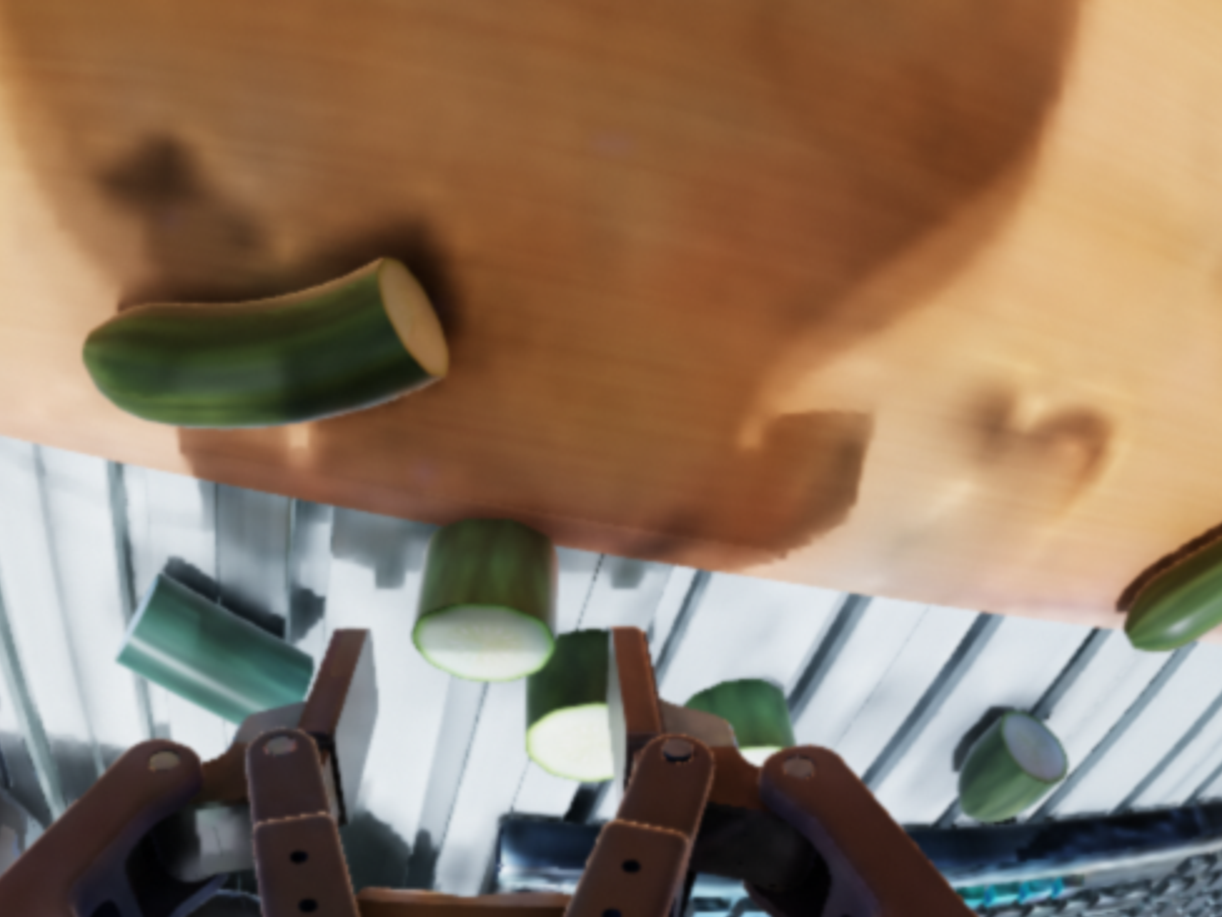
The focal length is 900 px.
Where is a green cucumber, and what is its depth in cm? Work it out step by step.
Pixel: (369, 354)
Edges: (254, 301), (278, 425)
Apparent size = sqrt((278 - 254)**2 + (425 - 301)**2) = 126 px
Physical size ~ 2.2 cm
Depth = focal length * physical size / apparent size = 900 * 2.2 / 126 = 15.7 cm
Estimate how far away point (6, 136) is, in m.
0.144
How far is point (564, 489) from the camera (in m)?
0.188
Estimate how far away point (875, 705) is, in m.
0.238
